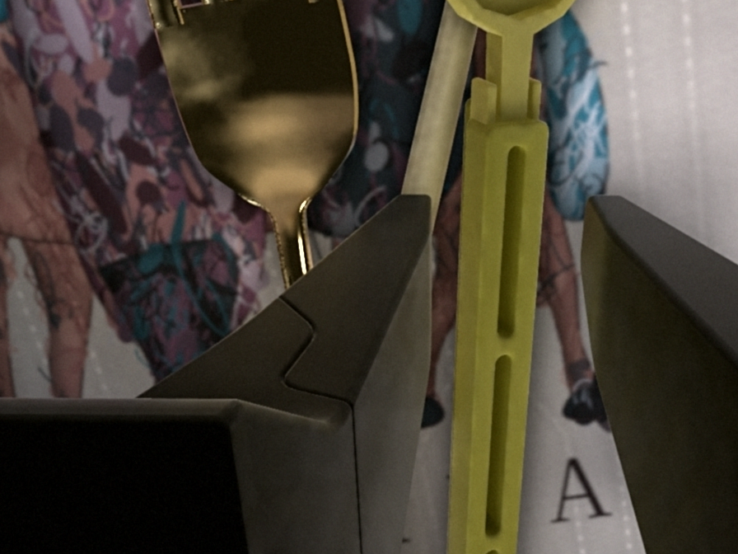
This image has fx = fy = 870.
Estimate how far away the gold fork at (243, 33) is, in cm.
12.0
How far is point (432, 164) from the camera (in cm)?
12.1
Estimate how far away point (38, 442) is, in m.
0.035
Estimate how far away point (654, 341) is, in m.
0.081
